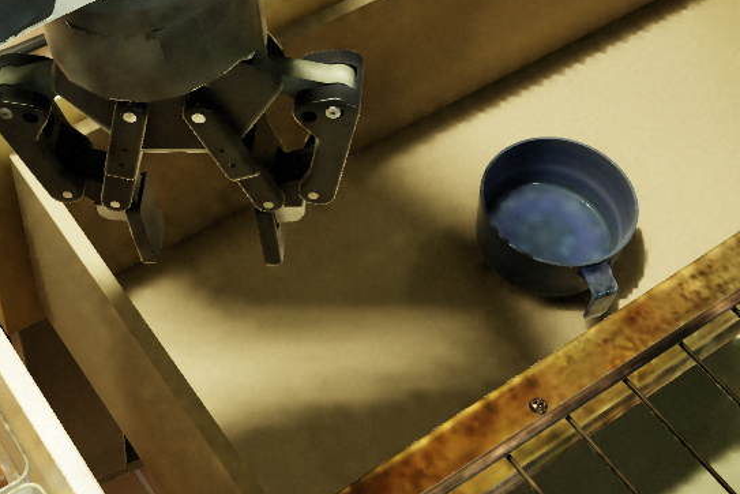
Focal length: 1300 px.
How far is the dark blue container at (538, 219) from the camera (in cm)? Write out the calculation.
Physical size ≈ 11.4 cm
Edges: (524, 290), (589, 146)
Size in pixels = √((589 − 524)² + (290 − 146)²) = 158 px
Depth = focal length × physical size ÷ size in pixels = 1300 × 11.4 ÷ 158 = 93.8 cm
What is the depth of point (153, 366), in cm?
67.4
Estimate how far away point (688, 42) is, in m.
1.03
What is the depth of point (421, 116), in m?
0.97
